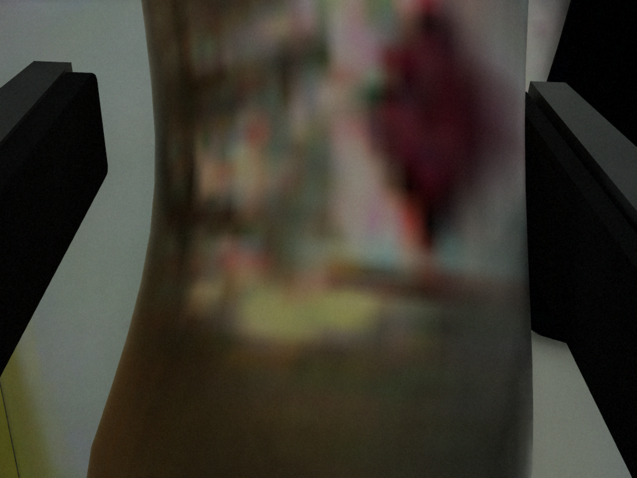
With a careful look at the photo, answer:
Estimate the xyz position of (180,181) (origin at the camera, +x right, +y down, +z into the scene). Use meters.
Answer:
(-0.013, -0.006, 0.068)

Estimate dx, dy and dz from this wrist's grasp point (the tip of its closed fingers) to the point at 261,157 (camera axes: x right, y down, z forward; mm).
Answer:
(-3, 6, -23)

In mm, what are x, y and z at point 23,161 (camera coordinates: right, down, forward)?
(-24, -6, 57)

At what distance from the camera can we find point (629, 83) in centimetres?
17.4

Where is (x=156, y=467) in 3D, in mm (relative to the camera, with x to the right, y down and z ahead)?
(-14, 20, 60)

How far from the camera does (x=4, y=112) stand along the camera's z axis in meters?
0.064

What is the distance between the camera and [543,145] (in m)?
0.067

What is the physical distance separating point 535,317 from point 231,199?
5.00 inches

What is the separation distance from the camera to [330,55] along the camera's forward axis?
0.175 feet

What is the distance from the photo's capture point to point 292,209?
0.181 feet

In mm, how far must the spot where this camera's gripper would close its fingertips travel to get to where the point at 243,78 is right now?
22

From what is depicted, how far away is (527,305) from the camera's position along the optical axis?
0.060 meters

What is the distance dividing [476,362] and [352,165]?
0.018m

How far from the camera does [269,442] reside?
2.12 inches

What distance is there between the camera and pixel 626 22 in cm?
17.5

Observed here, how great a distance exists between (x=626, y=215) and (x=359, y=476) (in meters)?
0.029

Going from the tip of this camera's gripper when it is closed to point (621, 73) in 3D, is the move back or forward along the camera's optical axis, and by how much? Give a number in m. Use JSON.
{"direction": "forward", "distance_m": 0.093}

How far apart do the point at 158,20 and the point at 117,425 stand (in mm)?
41

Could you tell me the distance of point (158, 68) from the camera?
0.074m

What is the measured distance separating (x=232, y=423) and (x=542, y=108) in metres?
0.046

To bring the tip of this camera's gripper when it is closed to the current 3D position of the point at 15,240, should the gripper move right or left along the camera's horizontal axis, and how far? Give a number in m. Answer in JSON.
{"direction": "left", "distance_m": 0.022}
